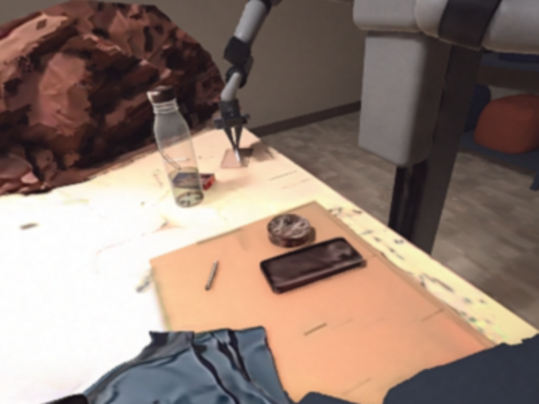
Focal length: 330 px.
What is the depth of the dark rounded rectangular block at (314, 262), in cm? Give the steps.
Physical span ≈ 16.9 cm
Opposite edges: (265, 279), (355, 249)
Apparent span = √((355 − 265)² + (279 − 249)²) = 95 px
Depth = focal length × physical span / apparent span = 330 × 16.9 / 95 = 58.7 cm
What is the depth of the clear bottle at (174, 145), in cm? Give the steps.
Physical span ≈ 23.6 cm
Opposite edges: (160, 102), (194, 205)
Apparent span = √((194 − 160)² + (205 − 102)²) = 108 px
Depth = focal length × physical span / apparent span = 330 × 23.6 / 108 = 72.1 cm
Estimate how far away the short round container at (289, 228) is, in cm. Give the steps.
Physical span ≈ 8.1 cm
Opposite edges: (266, 230), (309, 230)
Apparent span = 309 − 266 = 43 px
Depth = focal length × physical span / apparent span = 330 × 8.1 / 43 = 62.2 cm
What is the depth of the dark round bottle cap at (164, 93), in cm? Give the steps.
Physical span ≈ 5.5 cm
Opposite edges: (148, 97), (175, 91)
Apparent span = √((175 − 148)² + (97 − 91)²) = 28 px
Depth = focal length × physical span / apparent span = 330 × 5.5 / 28 = 64.8 cm
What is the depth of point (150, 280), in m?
0.596
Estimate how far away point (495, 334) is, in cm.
43.7
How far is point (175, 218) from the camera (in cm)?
75.8
